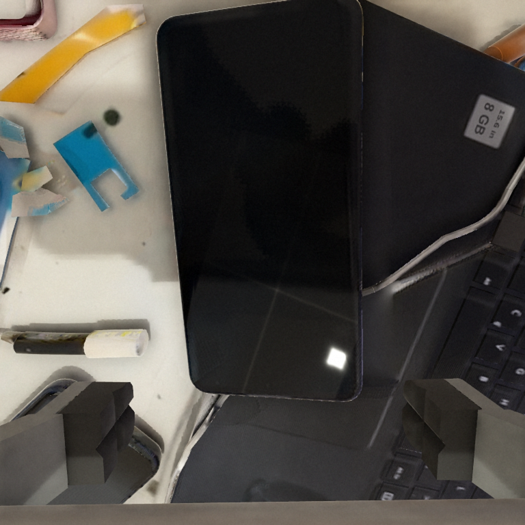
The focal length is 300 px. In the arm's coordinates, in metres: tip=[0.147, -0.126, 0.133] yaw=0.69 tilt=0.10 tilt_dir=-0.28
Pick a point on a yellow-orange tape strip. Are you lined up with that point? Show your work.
Yellow-orange tape strip: pixel (45, 78)
Where the gripper would land: (260, 338)
Offset right in the image: about -0.089 m
Offset up in the image: about 0.109 m
Image right, in the arm's axes = (cos(yaw), sin(yaw)) = (cos(0.69), sin(0.69)) = (0.771, 0.637)
Image up, in the arm's axes = (-sin(yaw), cos(yaw)) = (-0.637, 0.771)
Move = offset right * image right + offset up * image up = -0.089 * (0.771, 0.637) + 0.109 * (-0.637, 0.771) = (-0.138, 0.027) m
Target = tip + move = (0.147, -0.126) + (-0.138, 0.027) = (0.009, -0.099) m
Length of the move = sqrt((-0.138)^2 + 0.027^2) = 0.141 m
Lined up (within 0.02 m)? 0.141 >= 0.02, so no
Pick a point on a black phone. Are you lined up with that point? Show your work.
Black phone: pixel (300, 211)
Where the gripper would land: (260, 338)
Offset right in the image: about 0.016 m
Offset up in the image: about 0.054 m
Image right, in the arm's axes = (cos(yaw), sin(yaw)) = (cos(0.69), sin(0.69)) = (0.771, 0.637)
Image up, in the arm's axes = (-sin(yaw), cos(yaw)) = (-0.637, 0.771)
Move = offset right * image right + offset up * image up = 0.016 * (0.771, 0.637) + 0.054 * (-0.637, 0.771) = (-0.022, 0.052) m
Target = tip + move = (0.147, -0.126) + (-0.022, 0.052) = (0.125, -0.074) m
Length of the move = sqrt((-0.022)^2 + 0.052^2) = 0.056 m
Lined up (within 0.02 m)? 0.056 >= 0.02, so no
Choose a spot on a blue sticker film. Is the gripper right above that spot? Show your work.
Blue sticker film: pixel (86, 148)
Where the gripper would land: (260, 338)
Offset right in the image: about -0.076 m
Offset up in the image: about 0.081 m
Image right, in the arm's axes = (cos(yaw), sin(yaw)) = (cos(0.69), sin(0.69)) = (0.771, 0.637)
Image up, in the arm's axes = (-sin(yaw), cos(yaw)) = (-0.637, 0.771)
Move = offset right * image right + offset up * image up = -0.076 * (0.771, 0.637) + 0.081 * (-0.637, 0.771) = (-0.110, 0.014) m
Target = tip + move = (0.147, -0.126) + (-0.110, 0.014) = (0.037, -0.112) m
Length of the move = sqrt((-0.110)^2 + 0.014^2) = 0.111 m
Lined up (within 0.02 m)? 0.111 >= 0.02, so no
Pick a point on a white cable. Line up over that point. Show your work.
White cable: pixel (513, 183)
Where the gripper would land: (260, 338)
Offset right in the image: about 0.114 m
Offset up in the image: about 0.066 m
Image right, in the arm's axes = (cos(yaw), sin(yaw)) = (cos(0.69), sin(0.69)) = (0.771, 0.637)
Image up, in the arm's axes = (-sin(yaw), cos(yaw)) = (-0.637, 0.771)
Move = offset right * image right + offset up * image up = 0.114 * (0.771, 0.637) + 0.066 * (-0.637, 0.771) = (0.046, 0.124) m
Target = tip + move = (0.147, -0.126) + (0.046, 0.124) = (0.193, -0.002) m
Length of the move = sqrt(0.046^2 + 0.124^2) = 0.132 m
Lined up before the move (within 0.02 m)? 0.132 >= 0.02, so no
